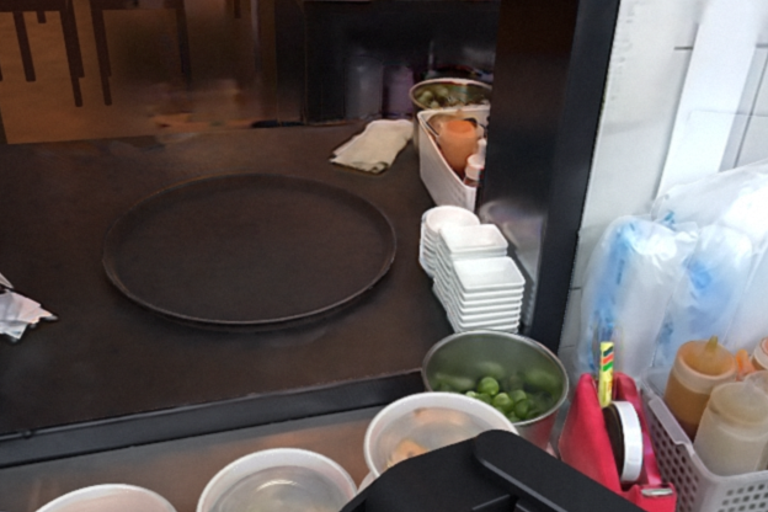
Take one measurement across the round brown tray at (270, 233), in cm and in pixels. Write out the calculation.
Real size ≈ 39.7 cm
Edge pixels: (102, 252), (394, 252)
Size in pixels = 394 − 102 = 292 px
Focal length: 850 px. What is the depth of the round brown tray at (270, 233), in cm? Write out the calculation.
Depth = focal length × real size ÷ size in pixels = 850 × 39.7 ÷ 292 = 115.6 cm
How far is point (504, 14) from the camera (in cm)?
101.3
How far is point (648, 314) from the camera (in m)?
0.93
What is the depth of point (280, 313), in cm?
108.2
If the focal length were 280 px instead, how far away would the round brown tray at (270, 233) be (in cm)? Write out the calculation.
Depth = focal length × real size ÷ size in pixels = 280 × 39.7 ÷ 292 = 38.1 cm
